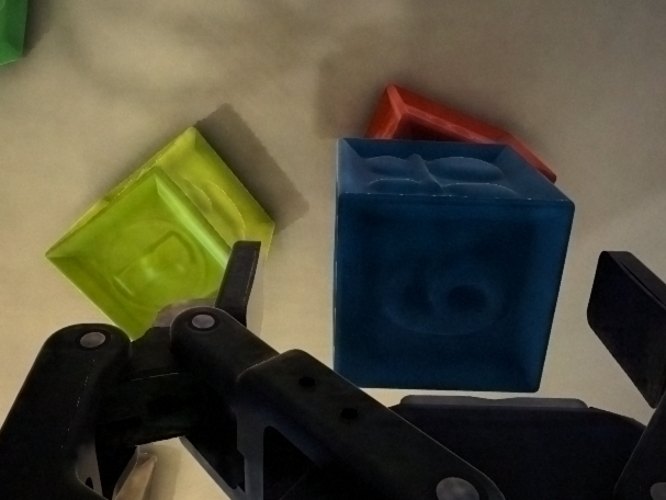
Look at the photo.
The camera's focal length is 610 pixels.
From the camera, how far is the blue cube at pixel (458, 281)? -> 15.0 cm, roughly.
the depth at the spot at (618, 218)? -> Close to 26.0 cm.
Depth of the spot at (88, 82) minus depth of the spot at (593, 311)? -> by 7.5 cm
